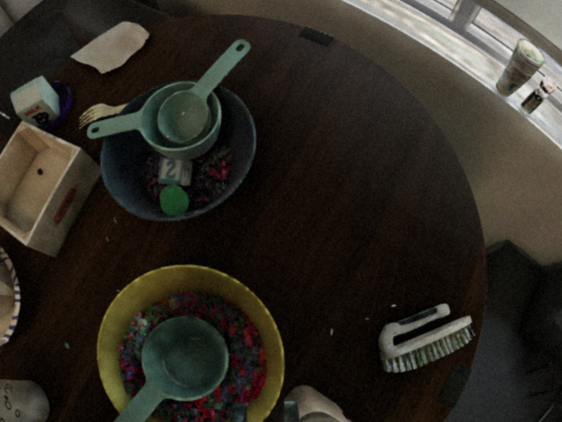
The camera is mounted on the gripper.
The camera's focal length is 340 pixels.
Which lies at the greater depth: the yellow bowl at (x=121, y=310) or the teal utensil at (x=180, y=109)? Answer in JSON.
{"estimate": "teal utensil"}

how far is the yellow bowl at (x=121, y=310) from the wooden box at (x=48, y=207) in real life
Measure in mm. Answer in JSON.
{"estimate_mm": 151}

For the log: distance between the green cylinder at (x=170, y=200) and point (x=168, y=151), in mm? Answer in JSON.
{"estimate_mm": 54}

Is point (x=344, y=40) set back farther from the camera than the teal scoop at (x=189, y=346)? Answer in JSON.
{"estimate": true}

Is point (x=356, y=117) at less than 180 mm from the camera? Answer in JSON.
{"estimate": false}

